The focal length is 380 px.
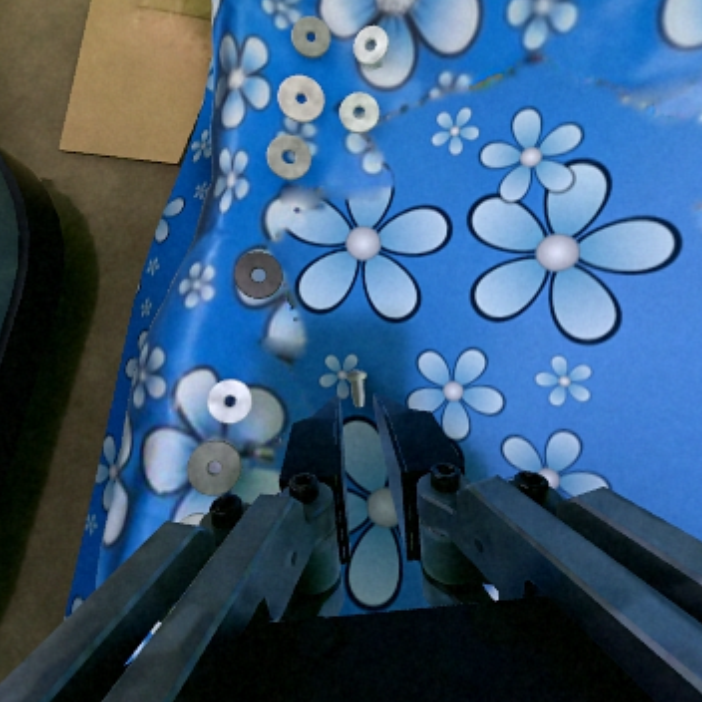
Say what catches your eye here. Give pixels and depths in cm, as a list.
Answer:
- silver washer [300, 114]: 14.8 cm
- flat beige rectangle [156, 38]: 42.3 cm

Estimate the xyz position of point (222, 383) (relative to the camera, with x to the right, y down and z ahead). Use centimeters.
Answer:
(-5.0, 1.1, 14.3)

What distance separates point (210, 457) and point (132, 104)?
18.93 inches

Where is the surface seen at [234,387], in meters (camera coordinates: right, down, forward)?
(-0.046, 0.013, 0.144)

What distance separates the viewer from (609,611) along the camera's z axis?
1.52 inches

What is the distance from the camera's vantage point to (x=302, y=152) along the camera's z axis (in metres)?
0.149

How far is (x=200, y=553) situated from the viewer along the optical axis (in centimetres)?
5.3

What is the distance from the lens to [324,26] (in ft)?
0.480

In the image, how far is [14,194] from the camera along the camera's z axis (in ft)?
1.028

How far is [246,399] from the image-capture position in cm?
14.5

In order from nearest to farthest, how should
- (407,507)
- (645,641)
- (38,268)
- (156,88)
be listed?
1. (645,641)
2. (407,507)
3. (38,268)
4. (156,88)

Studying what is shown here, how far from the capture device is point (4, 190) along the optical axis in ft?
1.000

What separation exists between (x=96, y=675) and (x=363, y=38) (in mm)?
193

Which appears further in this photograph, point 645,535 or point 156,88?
point 156,88

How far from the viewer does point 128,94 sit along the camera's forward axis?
0.420 meters

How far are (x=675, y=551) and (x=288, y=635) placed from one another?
4.3 cm

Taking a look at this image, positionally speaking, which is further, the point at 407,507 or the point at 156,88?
the point at 156,88
